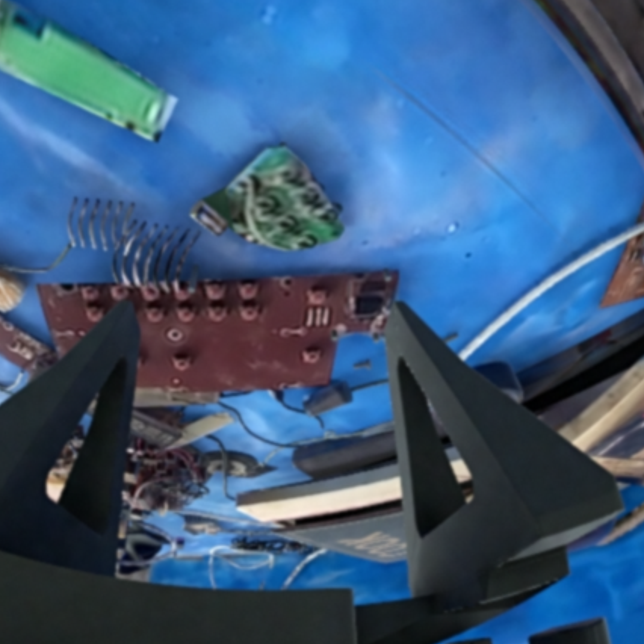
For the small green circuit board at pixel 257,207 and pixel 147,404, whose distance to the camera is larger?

pixel 147,404

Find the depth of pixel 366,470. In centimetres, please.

30.7 cm

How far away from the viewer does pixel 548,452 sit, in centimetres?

6.8 cm

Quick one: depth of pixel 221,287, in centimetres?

17.9 cm

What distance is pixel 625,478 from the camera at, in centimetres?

26.4 cm

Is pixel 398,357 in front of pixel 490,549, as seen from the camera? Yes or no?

no

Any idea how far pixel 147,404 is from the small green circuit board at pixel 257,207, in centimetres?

12.9 cm

